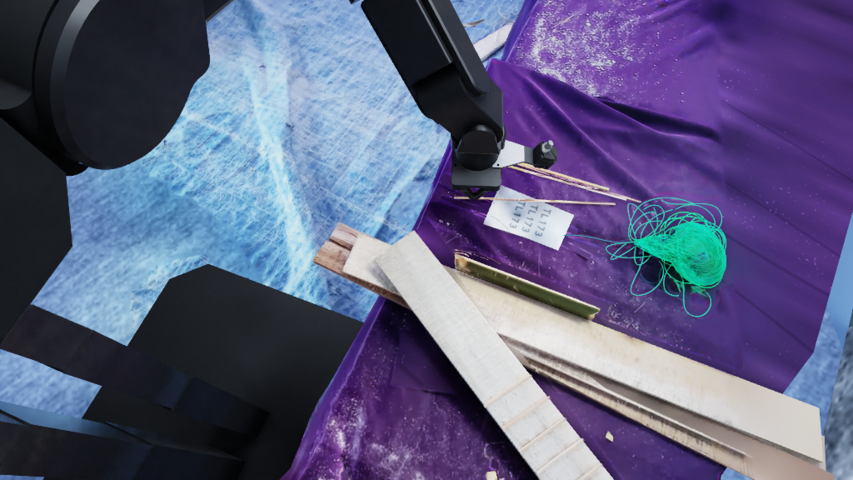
1. distance from camera to the white paper label seen at (548, 233) (mm)?
814 mm
2. Let me know the length of the white paper label seen at (548, 233). Use mm.
120 mm
3. Estimate the distance that separates the pale wooden board seen at (440, 294) and the bamboo strip seen at (514, 285). Use mm.
104 mm
4. From the green cord coil seen at (697, 260), how far is the white paper label seen at (548, 233) (mm)?
208 mm
